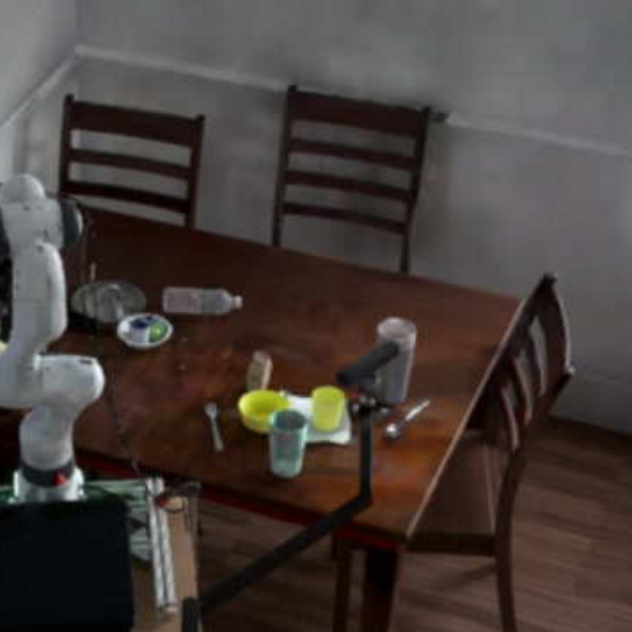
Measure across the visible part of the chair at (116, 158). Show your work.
Real span ≈ 41.6 cm
Edge pixels: (60, 150), (200, 171)
Apparent span = √((200 − 60)² + (171 − 150)²) = 142 px
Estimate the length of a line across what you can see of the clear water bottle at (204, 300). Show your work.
Real span ≈ 18.0 cm
Edge pixels: (163, 300), (233, 300)
Apparent span = 233 − 163 = 70 px
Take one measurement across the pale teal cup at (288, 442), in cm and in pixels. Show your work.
Real span ≈ 15.4 cm
Edge pixels: (288, 410), (288, 477)
Apparent span = 477 − 410 = 67 px
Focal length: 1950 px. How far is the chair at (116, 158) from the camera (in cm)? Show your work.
Distance = focal length × real span / apparent span = 1950 × 41.6 / 142 = 571.3 cm
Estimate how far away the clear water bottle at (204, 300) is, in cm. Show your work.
Distance = focal length × real span / apparent span = 1950 × 18.0 / 70 = 501.4 cm
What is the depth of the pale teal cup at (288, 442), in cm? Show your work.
Distance = focal length × real span / apparent span = 1950 × 15.4 / 67 = 448.2 cm
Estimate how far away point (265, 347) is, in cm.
487.2
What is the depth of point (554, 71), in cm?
523.0
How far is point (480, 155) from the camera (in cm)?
547.1
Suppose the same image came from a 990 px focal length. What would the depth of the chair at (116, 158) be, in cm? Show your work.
Distance = focal length × real span / apparent span = 990 × 41.6 / 142 = 290.0 cm
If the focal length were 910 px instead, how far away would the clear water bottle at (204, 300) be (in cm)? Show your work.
Distance = focal length × real span / apparent span = 910 × 18.0 / 70 = 234.0 cm
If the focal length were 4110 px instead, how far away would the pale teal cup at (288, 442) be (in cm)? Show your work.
Distance = focal length × real span / apparent span = 4110 × 15.4 / 67 = 944.7 cm
